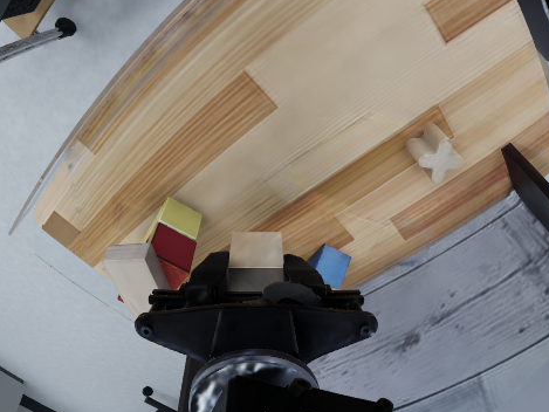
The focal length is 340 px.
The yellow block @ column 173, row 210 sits 23.3 centimeters from the camera.
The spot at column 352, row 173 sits 23.1 centimeters from the camera.
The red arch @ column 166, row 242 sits 20.7 centimeters from the camera.
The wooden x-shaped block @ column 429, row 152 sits 19.7 centimeters from the camera.
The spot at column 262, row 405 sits 7.4 centimeters from the camera.
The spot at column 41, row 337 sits 135.9 centimeters from the camera.
